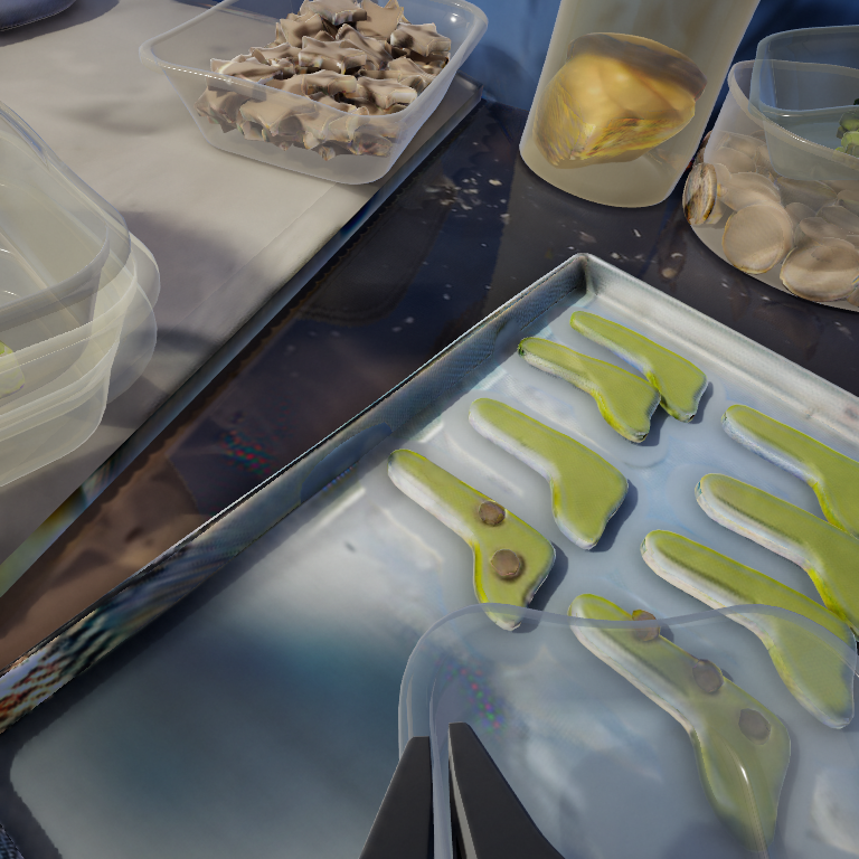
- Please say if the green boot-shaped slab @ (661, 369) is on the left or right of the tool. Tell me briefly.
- Right!
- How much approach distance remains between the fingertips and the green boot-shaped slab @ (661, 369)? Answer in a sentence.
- That'd be 19cm.
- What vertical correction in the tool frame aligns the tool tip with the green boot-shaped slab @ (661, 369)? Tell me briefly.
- Target offset 2cm up.
